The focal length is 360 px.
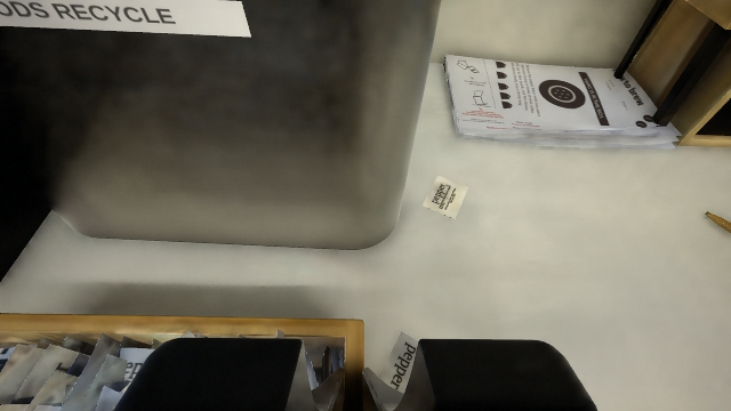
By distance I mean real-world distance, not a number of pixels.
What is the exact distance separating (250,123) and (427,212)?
15.4 centimetres

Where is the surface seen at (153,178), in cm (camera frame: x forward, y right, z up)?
(19.4, -11.5, 1.5)

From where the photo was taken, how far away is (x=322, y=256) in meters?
0.245

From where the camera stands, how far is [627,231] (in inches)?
10.69

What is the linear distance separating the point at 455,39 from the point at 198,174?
31.3 centimetres

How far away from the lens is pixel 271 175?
19.0 centimetres

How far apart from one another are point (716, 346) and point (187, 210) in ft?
1.092

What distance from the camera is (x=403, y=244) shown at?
0.833 ft

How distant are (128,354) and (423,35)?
0.173m

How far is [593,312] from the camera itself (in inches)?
9.04

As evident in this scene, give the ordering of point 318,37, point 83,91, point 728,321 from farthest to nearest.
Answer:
point 728,321 → point 83,91 → point 318,37

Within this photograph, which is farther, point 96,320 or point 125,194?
point 125,194

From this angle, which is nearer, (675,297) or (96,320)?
(96,320)

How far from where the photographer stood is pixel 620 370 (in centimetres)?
20.8

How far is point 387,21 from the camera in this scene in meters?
0.128

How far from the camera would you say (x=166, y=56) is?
0.138m

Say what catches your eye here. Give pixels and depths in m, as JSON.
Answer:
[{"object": "pepper packet", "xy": [443, 196], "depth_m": 0.281}]

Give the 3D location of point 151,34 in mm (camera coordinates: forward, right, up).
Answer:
(132, -79, 63)
